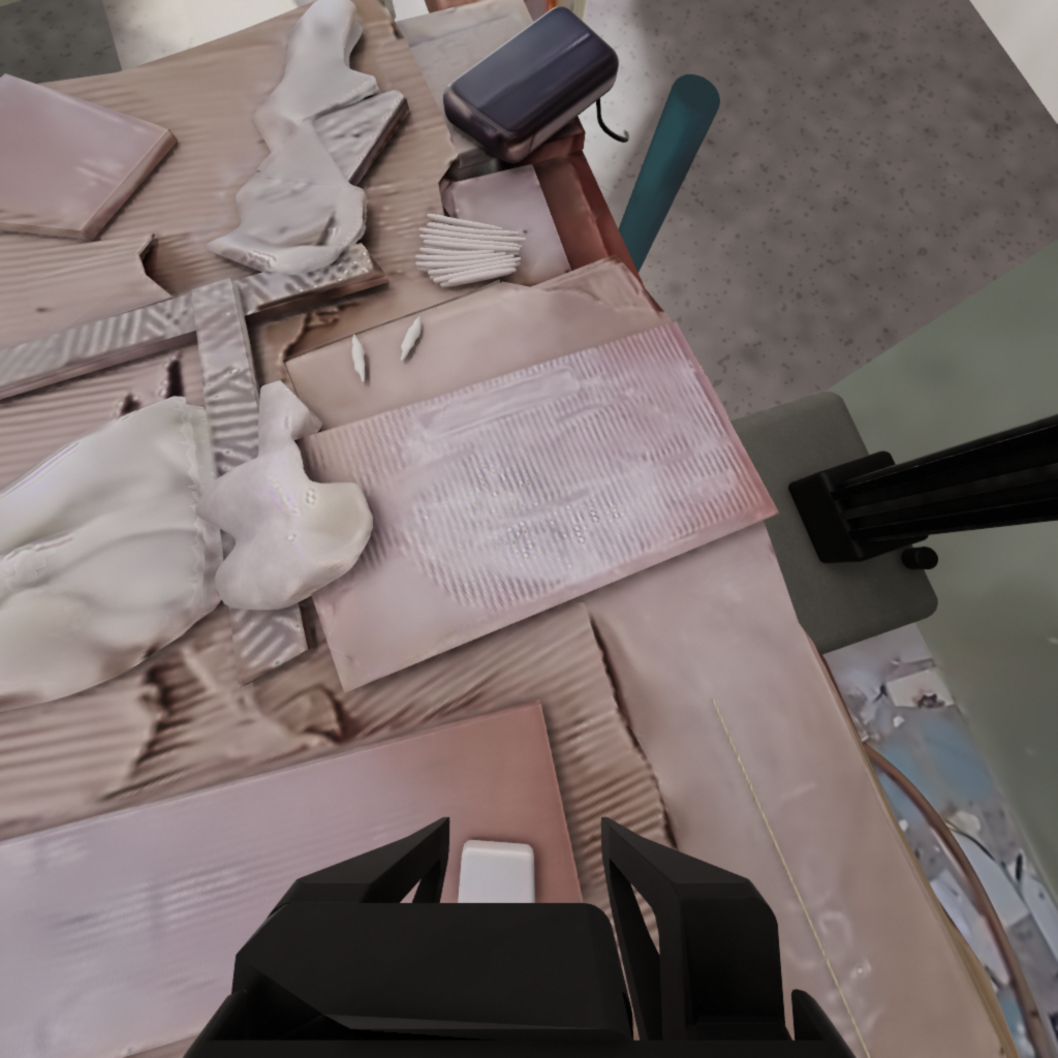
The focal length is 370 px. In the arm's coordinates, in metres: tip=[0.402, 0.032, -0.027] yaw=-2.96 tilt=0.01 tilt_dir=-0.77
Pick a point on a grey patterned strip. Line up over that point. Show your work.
Grey patterned strip: pixel (212, 322)
Going straight down, the gripper lands at: (527, 751)
Error right in the image ≈ -0.226 m
Error up in the image ≈ 0.282 m
Image right, in the arm's axes = (cos(yaw), sin(yaw)) = (cos(-2.96), sin(-2.96)) = (-0.984, -0.181)
Image up, in the arm's axes = (-sin(yaw), cos(yaw)) = (0.181, -0.984)
Move = error right · image right + error up · image up = -0.226 · (-0.984, -0.181) + 0.282 · (0.181, -0.984) = (0.273, -0.237) m
New position = tip + move = (0.402, 0.032) + (0.273, -0.237) = (0.675, -0.205) m
Distance to move = √(0.273² + (-0.237)²) = 0.362 m
Already lined up (within 0.02 m)? 0.362 ≥ 0.02, so no
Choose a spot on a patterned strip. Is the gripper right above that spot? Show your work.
Patterned strip: pixel (60, 354)
Going straight down, the gripper lands at: (527, 751)
Error right in the image ≈ -0.334 m
Error up in the image ≈ 0.260 m
Image right, in the arm's axes = (cos(yaw), sin(yaw)) = (cos(-2.96), sin(-2.96)) = (-0.984, -0.181)
Image up, in the arm's axes = (-sin(yaw), cos(yaw)) = (0.181, -0.984)
Move = error right · image right + error up · image up = -0.334 · (-0.984, -0.181) + 0.260 · (0.181, -0.984) = (0.376, -0.195) m
New position = tip + move = (0.402, 0.032) + (0.376, -0.195) = (0.778, -0.163) m
Distance to move = √(0.376² + (-0.195)²) = 0.424 m
Lined up (within 0.02 m)? 0.424 ≥ 0.02, so no
